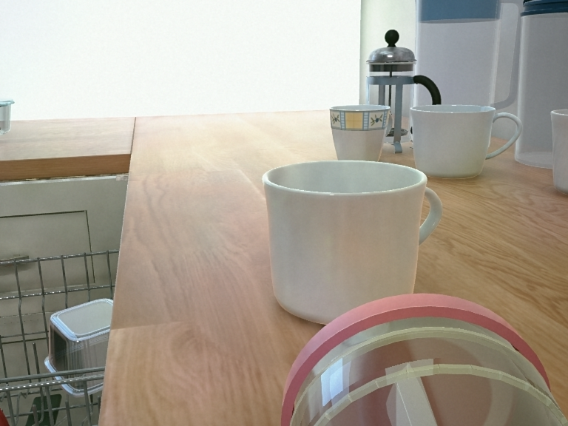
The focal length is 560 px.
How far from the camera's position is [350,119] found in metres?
0.746

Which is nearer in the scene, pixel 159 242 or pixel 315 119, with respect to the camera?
pixel 159 242

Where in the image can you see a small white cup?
(361, 141)

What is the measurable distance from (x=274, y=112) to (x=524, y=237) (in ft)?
3.706

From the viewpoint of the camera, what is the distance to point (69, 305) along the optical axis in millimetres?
932

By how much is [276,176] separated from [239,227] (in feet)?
0.533

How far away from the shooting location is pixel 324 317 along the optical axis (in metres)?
0.317

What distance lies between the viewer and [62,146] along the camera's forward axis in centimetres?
101.2

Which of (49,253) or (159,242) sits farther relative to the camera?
(49,253)

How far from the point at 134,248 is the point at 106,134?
765 mm

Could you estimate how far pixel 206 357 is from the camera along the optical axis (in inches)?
11.48

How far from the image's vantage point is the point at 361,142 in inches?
29.70

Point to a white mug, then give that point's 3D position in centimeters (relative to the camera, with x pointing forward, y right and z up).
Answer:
(467, 129), at (66.3, 21.6, 9.9)

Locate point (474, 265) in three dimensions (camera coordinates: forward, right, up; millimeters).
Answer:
(412, 139, -38)

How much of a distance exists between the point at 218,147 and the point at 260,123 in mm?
358

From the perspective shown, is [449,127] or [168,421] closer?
[168,421]

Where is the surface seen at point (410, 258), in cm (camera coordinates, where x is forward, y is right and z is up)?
(32.2, 7.3, -2.6)

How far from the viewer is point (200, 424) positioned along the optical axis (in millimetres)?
238

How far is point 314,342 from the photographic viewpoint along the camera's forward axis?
0.166 metres
